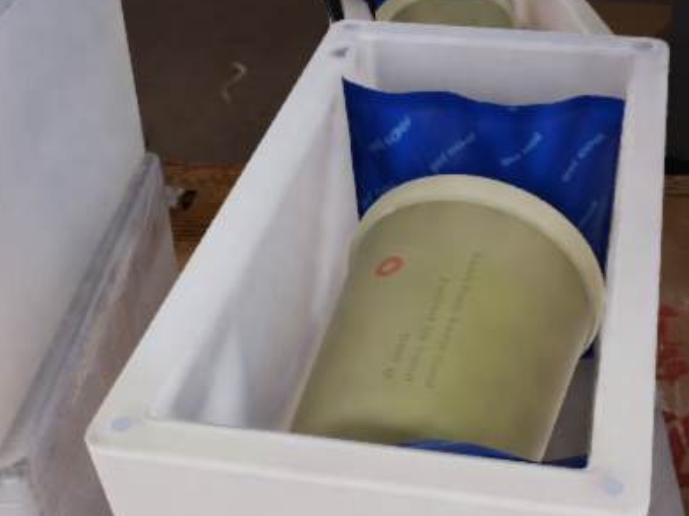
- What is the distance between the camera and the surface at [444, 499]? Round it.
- 0.27 m.
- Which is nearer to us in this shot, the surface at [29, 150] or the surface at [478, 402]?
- The surface at [478, 402].
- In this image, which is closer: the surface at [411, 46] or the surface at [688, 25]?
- The surface at [411, 46].
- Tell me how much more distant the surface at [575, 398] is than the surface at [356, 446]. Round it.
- 0.20 m.
